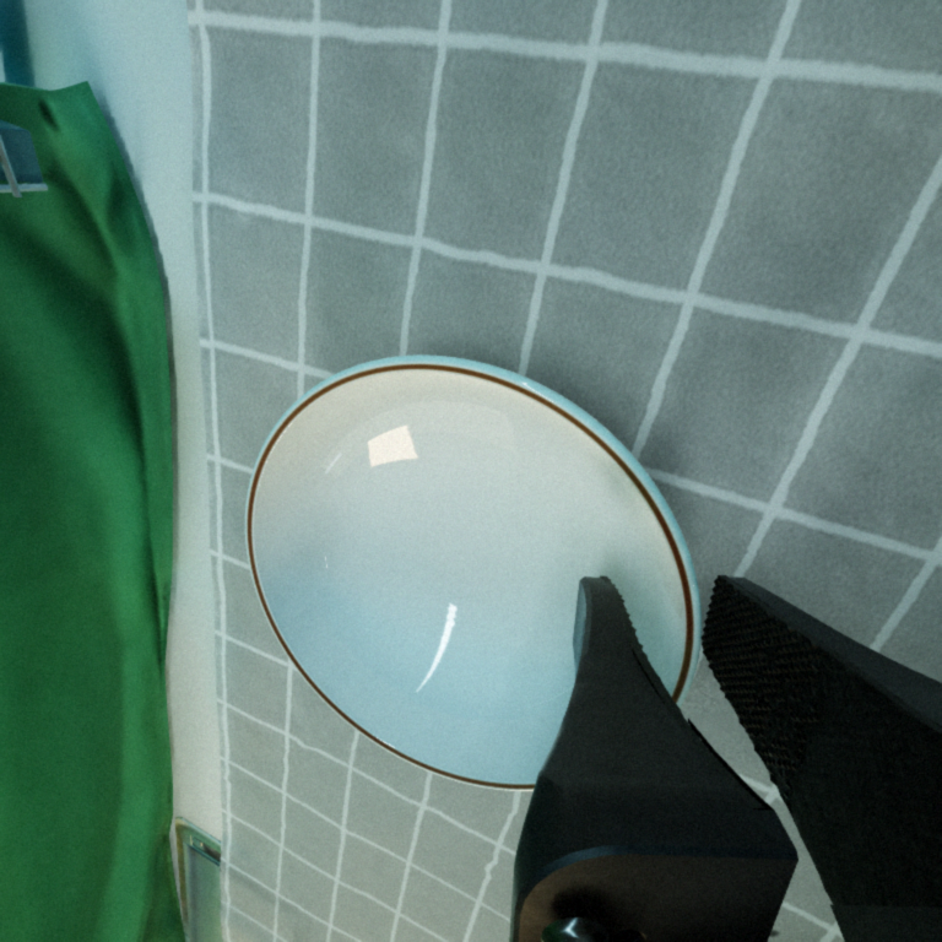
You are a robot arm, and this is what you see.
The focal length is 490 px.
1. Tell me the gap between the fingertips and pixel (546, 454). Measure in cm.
4.9 cm
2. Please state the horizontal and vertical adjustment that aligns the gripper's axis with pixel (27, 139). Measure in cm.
17.6 cm to the left / 11.3 cm up
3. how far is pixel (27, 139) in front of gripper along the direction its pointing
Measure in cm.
6.4 cm
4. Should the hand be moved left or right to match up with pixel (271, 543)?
left
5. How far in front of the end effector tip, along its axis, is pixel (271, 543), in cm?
3.2 cm
